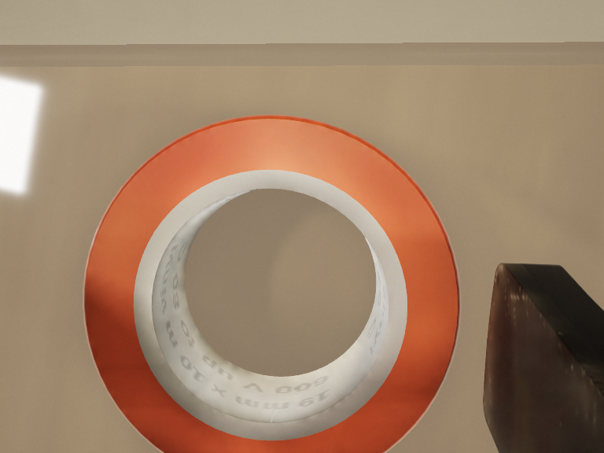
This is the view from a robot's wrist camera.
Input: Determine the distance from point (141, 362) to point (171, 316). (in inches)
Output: 0.4 in
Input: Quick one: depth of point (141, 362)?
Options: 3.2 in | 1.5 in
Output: 3.2 in
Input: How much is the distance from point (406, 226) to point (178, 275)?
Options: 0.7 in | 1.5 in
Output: 1.5 in
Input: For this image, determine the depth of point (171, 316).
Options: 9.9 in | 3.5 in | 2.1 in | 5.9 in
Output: 3.5 in
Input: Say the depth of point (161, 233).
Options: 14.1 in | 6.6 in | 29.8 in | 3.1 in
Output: 3.1 in
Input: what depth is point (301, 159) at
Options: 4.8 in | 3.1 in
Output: 3.1 in
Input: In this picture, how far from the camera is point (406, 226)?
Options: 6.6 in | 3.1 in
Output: 3.1 in
